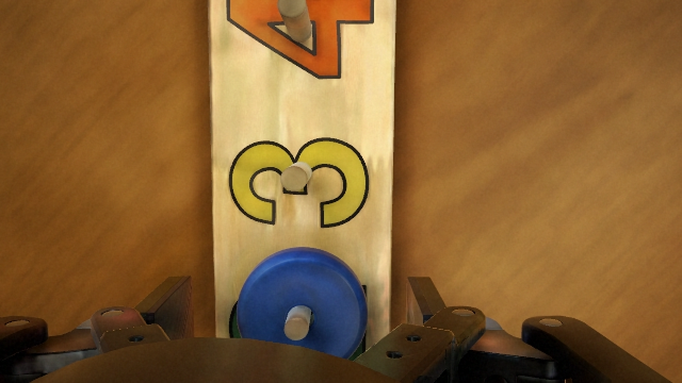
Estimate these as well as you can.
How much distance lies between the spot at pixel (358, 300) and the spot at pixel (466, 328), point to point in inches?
2.1 inches.
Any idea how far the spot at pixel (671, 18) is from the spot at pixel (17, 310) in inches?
8.9 inches.
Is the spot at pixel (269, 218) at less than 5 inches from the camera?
No.
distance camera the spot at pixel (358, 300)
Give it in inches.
7.1 inches.
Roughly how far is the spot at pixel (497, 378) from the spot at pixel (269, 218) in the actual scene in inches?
3.2 inches.
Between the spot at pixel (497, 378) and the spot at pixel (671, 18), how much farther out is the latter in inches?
1.9 inches.
